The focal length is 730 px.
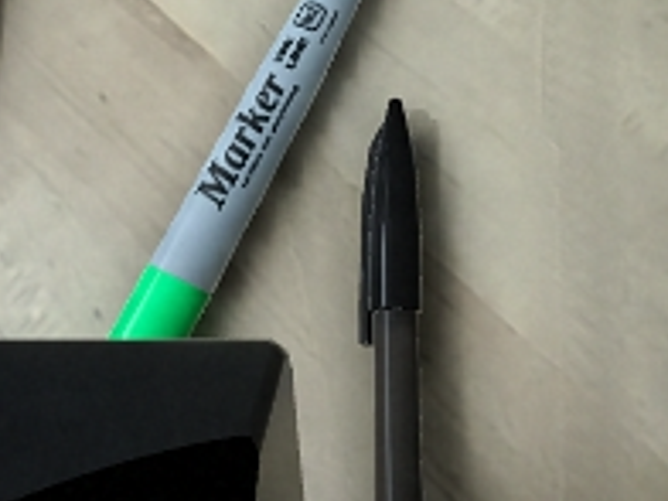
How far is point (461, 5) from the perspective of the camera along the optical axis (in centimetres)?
15.7

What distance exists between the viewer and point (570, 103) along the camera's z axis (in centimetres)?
14.8

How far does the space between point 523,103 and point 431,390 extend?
6.1cm

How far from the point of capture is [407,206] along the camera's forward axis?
13.7 cm

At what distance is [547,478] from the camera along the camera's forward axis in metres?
0.135

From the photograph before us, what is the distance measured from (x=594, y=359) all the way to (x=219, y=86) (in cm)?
9.8

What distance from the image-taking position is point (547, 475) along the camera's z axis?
0.135 meters

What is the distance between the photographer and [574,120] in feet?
0.482

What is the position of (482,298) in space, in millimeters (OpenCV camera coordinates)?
(29, 8, 143)

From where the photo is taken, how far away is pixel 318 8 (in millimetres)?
150

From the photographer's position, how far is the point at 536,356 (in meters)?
0.139

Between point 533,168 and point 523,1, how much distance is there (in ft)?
0.129

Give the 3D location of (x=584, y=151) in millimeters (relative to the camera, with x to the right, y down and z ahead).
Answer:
(52, -21, 145)
